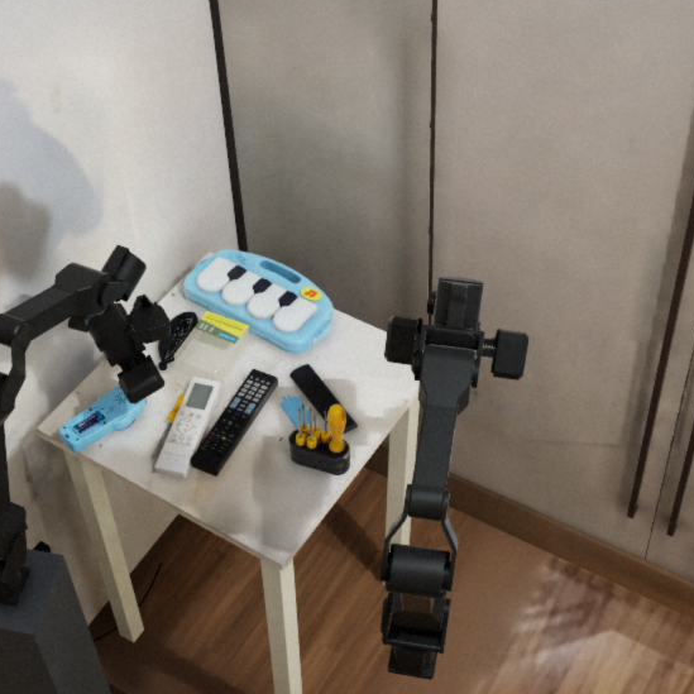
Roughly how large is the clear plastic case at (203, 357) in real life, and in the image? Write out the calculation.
Physical size ≈ 13.6 cm
Opposite edges: (186, 382), (232, 319)
Size in pixels = √((232 − 186)² + (382 − 319)²) = 78 px
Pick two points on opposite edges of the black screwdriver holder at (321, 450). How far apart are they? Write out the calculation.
Physical size ≈ 9.8 cm
Opposite edges: (289, 443), (350, 460)
Size in pixels = √((350 − 289)² + (460 − 443)²) = 63 px
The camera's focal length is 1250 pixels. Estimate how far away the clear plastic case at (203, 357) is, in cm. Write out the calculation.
Depth = focal length × physical size / size in pixels = 1250 × 13.6 / 78 = 217.9 cm
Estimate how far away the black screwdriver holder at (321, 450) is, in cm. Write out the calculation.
Depth = focal length × physical size / size in pixels = 1250 × 9.8 / 63 = 194.4 cm
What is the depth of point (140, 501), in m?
2.624
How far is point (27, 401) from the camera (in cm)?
209.8
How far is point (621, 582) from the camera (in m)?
2.627
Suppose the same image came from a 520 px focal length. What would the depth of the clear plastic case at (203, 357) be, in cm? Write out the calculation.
Depth = focal length × physical size / size in pixels = 520 × 13.6 / 78 = 90.7 cm
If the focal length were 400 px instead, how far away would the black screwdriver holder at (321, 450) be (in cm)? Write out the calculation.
Depth = focal length × physical size / size in pixels = 400 × 9.8 / 63 = 62.2 cm
